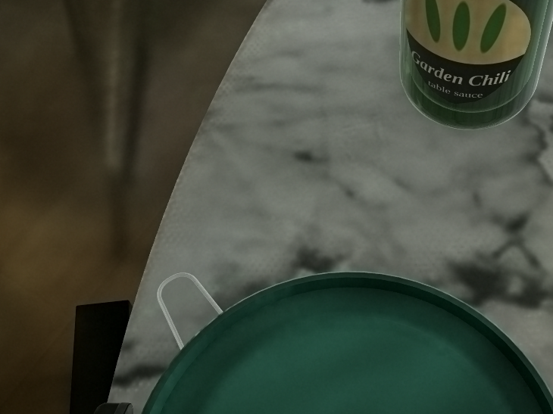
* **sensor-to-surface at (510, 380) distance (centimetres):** 17.6
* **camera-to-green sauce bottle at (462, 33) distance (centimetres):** 24.4
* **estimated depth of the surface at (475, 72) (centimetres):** 25.7
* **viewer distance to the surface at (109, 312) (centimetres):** 93.4
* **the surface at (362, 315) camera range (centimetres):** 18.4
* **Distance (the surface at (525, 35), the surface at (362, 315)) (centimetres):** 11.0
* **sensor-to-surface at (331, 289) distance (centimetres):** 18.8
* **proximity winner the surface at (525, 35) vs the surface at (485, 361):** surface at (485, 361)
